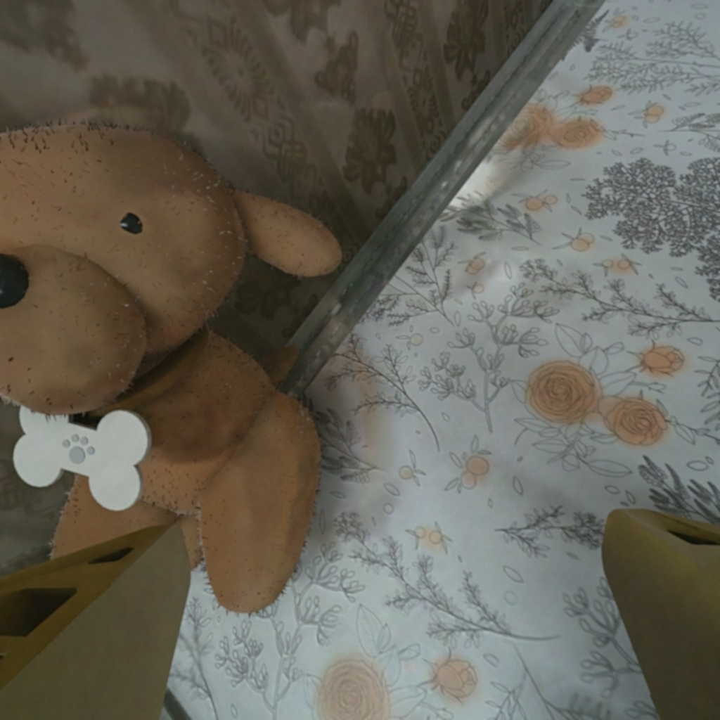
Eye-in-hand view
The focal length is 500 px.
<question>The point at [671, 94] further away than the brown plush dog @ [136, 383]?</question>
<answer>Yep</answer>
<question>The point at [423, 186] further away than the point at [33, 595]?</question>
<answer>Yep</answer>
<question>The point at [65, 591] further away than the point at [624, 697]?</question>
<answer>Nope</answer>
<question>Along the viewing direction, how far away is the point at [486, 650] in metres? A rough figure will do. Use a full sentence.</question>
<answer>From where the picture was taken, the point at [486, 650] is about 0.25 metres away.</answer>
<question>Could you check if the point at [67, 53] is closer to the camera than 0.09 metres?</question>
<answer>Nope</answer>
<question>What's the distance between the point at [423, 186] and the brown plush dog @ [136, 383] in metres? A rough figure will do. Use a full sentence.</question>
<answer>The actual distance between the point at [423, 186] and the brown plush dog @ [136, 383] is close to 0.33 metres.</answer>
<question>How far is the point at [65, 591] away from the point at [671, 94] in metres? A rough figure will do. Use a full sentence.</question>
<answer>The distance of the point at [65, 591] from the point at [671, 94] is about 0.45 metres.</answer>
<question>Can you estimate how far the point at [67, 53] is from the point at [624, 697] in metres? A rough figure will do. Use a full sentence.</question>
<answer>The real-world distance between the point at [624, 697] and the point at [67, 53] is approximately 0.39 metres.</answer>
